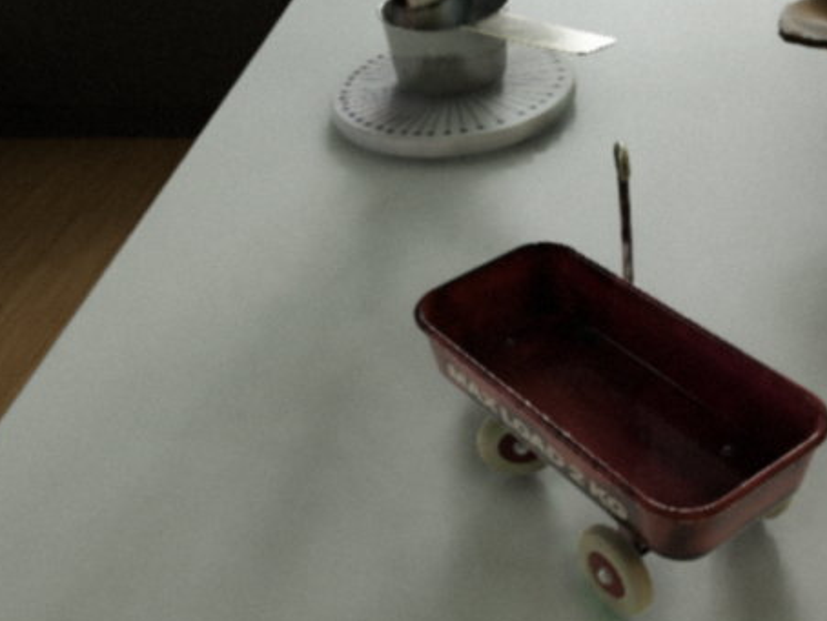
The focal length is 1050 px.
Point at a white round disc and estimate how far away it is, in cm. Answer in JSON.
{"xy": [512, 117], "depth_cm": 41.0}
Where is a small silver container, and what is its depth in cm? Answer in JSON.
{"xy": [425, 68], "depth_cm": 42.0}
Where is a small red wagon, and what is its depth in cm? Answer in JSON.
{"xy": [696, 412], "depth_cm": 24.6}
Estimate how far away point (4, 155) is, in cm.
215.9
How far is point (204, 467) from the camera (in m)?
0.289
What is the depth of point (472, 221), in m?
0.372
